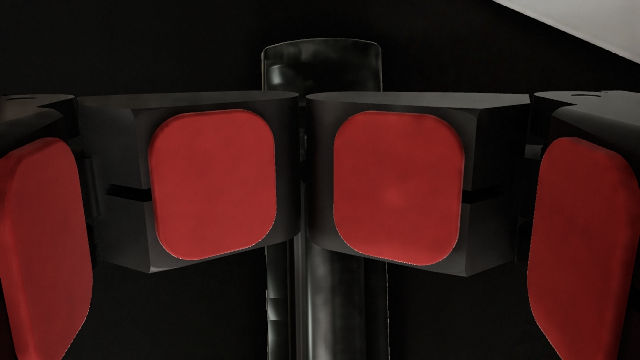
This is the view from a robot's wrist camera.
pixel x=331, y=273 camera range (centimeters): 17.1
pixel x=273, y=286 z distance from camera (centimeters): 19.0
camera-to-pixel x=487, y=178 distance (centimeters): 10.5
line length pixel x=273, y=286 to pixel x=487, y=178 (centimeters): 10.9
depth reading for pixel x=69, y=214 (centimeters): 8.4
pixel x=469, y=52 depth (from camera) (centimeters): 19.6
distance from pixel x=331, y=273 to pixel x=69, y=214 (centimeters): 10.3
